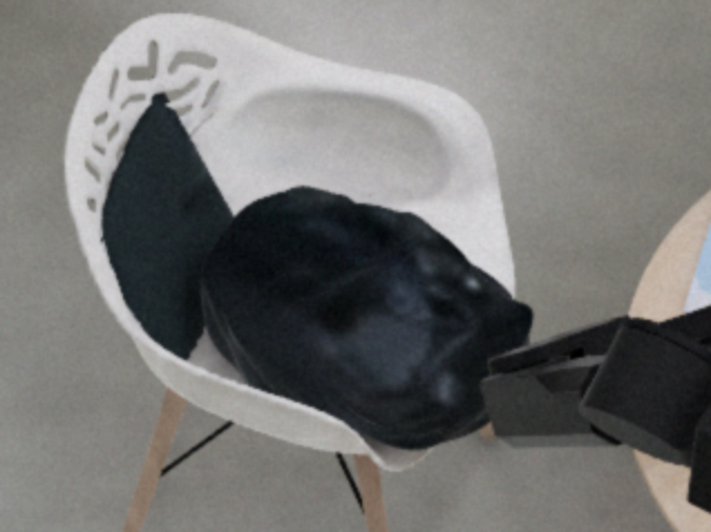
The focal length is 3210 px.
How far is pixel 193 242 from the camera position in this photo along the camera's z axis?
14.094 ft

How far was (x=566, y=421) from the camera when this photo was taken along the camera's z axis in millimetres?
3299

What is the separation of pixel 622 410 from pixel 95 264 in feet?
3.623

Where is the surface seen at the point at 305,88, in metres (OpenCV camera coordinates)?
(-0.069, -0.244, 4.394)

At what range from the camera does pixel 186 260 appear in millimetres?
4278

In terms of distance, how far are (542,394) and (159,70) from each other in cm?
107.7

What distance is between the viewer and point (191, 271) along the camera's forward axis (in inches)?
168.84

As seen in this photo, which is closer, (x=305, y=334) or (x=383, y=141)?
(x=305, y=334)

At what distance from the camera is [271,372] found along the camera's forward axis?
162.12 inches

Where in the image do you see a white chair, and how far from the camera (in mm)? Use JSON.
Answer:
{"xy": [300, 128], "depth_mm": 4444}

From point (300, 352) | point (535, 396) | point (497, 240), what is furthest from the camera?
point (497, 240)

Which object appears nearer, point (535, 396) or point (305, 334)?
point (535, 396)

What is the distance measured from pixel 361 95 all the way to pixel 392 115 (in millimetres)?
51

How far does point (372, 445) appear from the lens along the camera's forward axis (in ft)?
13.717

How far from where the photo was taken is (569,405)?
129.05 inches

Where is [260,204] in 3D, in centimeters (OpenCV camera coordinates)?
(-12.5, -8.1, 422.9)

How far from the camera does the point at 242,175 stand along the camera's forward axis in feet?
14.609

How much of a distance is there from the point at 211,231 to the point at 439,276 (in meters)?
0.366
